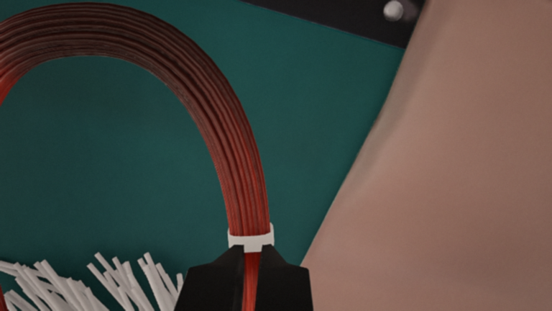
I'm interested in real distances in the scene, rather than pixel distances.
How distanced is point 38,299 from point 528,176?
0.802 ft

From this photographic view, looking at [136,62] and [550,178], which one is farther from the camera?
[550,178]

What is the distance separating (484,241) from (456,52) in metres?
0.095

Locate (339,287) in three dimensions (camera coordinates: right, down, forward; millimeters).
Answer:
(33, 67, 263)

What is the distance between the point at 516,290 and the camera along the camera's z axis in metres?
0.262

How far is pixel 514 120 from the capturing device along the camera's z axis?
0.239 meters

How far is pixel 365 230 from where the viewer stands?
10.00 inches

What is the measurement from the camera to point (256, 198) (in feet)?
0.500

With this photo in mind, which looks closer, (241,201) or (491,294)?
(241,201)

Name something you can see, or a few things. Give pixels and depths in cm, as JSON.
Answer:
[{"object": "red wire coil", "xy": [250, 214], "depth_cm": 15.3}]

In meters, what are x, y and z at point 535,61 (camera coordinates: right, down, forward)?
(0.117, -0.042, 0.231)

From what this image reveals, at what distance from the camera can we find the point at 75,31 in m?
0.142

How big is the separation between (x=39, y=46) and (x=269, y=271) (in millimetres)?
88

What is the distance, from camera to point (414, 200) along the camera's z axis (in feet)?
0.819

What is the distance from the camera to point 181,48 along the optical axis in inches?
5.59

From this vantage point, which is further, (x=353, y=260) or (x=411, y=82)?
(x=353, y=260)

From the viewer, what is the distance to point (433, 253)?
25.7 cm
